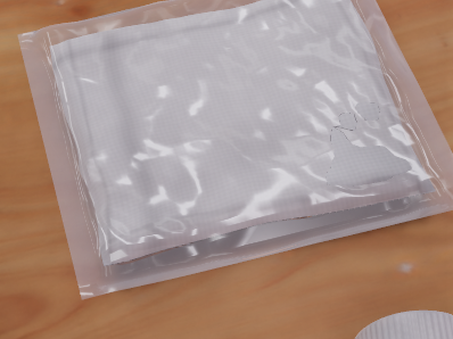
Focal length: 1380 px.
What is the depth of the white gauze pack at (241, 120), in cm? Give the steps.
Actual span ≈ 9.8 cm
Endpoints: (49, 167), (415, 78)
Span in the image = √((415 - 49)² + (167 - 78)²) = 377 px
Distance = focal length · actual span / span in the image = 1380 · 9.8 / 377 = 35.9 cm
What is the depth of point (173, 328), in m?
0.33
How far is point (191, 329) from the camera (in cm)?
33.1
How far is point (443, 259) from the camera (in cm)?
33.8
